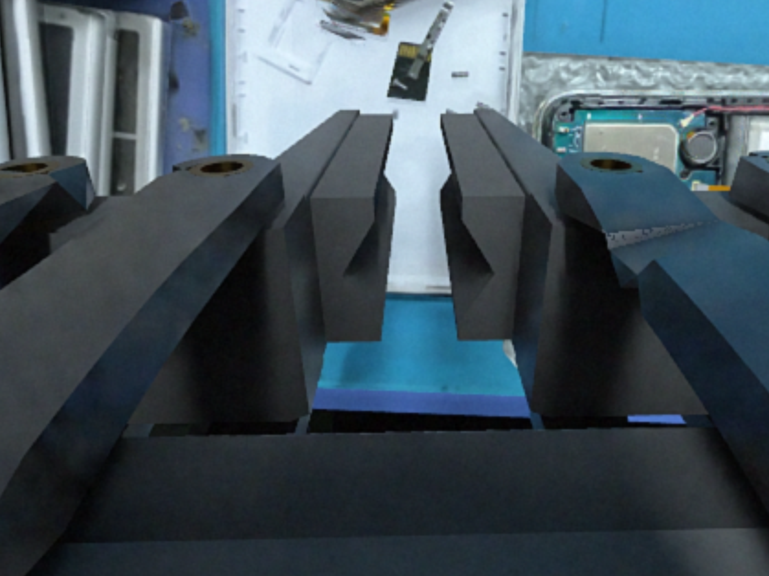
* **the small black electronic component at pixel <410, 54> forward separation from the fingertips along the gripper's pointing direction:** 3.3 centimetres
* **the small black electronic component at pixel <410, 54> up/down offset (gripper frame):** up: 2.1 centimetres
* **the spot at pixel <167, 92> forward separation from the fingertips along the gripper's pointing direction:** 3.7 centimetres
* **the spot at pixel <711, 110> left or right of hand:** right
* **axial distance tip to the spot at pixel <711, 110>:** 2.3 centimetres
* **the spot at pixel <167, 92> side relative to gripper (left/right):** left
